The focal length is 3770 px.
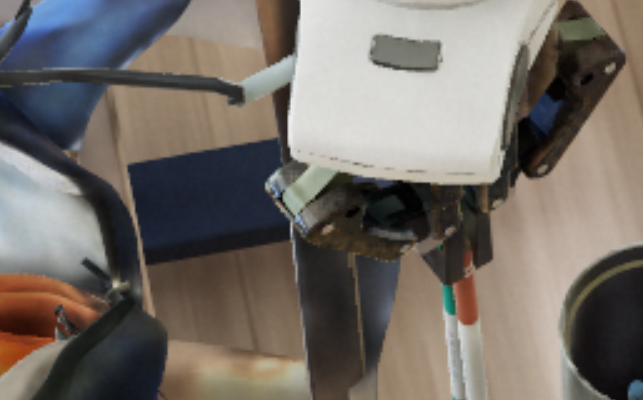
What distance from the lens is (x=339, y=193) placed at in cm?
122.7

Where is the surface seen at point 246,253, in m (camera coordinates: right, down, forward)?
(-0.052, 0.038, 2.631)

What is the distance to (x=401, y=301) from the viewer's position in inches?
102.58

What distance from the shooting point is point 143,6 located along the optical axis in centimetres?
169.1

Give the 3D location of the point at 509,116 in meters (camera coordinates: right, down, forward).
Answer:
(0.056, -0.025, 1.121)

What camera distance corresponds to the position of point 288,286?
2616 millimetres

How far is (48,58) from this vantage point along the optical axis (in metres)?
1.681

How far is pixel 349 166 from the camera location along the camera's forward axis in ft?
3.669

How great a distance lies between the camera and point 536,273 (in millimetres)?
2610

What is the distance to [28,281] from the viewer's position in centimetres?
170.9

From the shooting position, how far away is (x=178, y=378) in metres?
1.980

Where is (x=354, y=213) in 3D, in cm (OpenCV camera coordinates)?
(1.1, 0.5, 123.2)
